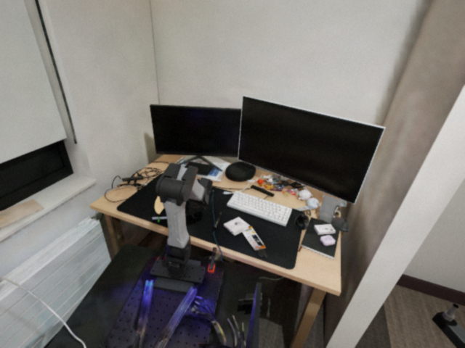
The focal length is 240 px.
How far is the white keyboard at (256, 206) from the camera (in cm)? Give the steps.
Real size ≈ 31.6 cm
Endpoints: (231, 198), (289, 217)
Size in the image = sqrt((289 - 231)^2 + (217 - 198)^2) = 61 px
Depth = focal length * real size / size in the image = 240 * 31.6 / 61 = 124.3 cm
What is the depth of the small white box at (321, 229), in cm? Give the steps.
Real size ≈ 9.4 cm
Endpoints: (315, 230), (334, 228)
Size in the image = sqrt((334 - 315)^2 + (230 - 228)^2) = 19 px
Depth = focal length * real size / size in the image = 240 * 9.4 / 19 = 118.7 cm
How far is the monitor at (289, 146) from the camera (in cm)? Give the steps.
Real size ≈ 70.5 cm
Endpoints: (239, 135), (370, 165)
Size in the image = sqrt((370 - 239)^2 + (165 - 135)^2) = 134 px
Depth = focal length * real size / size in the image = 240 * 70.5 / 134 = 126.3 cm
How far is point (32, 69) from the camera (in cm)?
109.3
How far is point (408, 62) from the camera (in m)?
1.188
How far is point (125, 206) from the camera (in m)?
1.251
